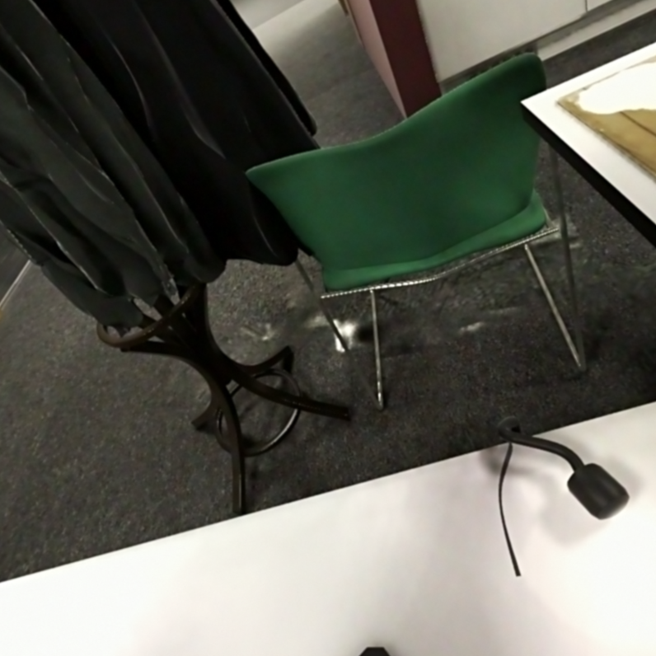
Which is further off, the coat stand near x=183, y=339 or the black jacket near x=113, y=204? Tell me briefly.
The coat stand, by depth.

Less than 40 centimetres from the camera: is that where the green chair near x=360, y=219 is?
no

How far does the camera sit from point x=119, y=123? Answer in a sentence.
Its depth is about 63.9 centimetres.

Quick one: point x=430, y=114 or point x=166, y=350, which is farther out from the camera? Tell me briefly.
point x=166, y=350

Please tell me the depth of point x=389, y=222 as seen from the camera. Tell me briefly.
Estimated at 79.1 centimetres.

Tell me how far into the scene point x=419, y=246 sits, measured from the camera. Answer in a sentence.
I'd estimate 84.7 centimetres.

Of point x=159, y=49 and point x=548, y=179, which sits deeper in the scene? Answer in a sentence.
It's point x=548, y=179.

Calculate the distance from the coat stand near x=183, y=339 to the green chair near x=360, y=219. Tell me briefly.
Approximately 54.6 centimetres.

